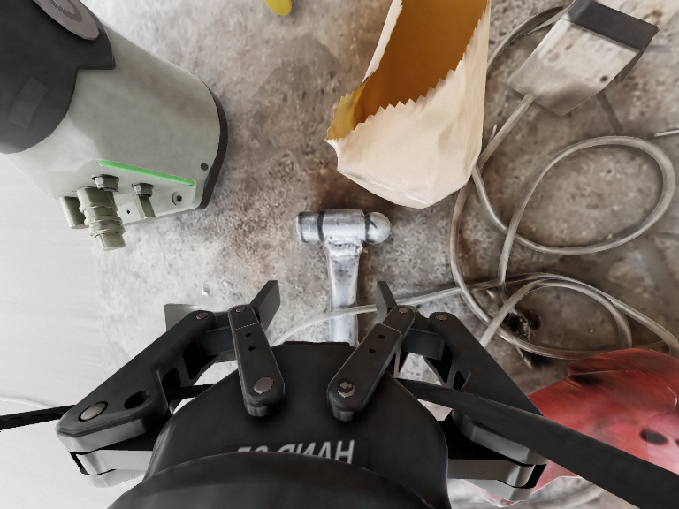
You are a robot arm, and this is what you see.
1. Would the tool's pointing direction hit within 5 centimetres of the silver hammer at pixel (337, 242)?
Yes.
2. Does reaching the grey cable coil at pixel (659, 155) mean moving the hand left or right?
Pretty sure it's right.
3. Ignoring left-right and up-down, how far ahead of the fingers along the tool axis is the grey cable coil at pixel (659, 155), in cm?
4.6 centimetres forward.
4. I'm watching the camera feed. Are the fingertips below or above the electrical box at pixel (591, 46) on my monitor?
In the image, the fingertips are below the electrical box at pixel (591, 46).
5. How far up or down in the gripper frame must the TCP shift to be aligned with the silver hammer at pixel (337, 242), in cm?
Move the gripper 2.4 centimetres up.
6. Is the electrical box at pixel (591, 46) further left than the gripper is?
No.
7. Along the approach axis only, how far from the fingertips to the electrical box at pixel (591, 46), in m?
Something like 0.047 metres.
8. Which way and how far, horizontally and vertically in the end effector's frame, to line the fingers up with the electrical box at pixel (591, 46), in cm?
Move the gripper 19.2 centimetres right and 17.4 centimetres up.
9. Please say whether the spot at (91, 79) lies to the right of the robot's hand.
No.
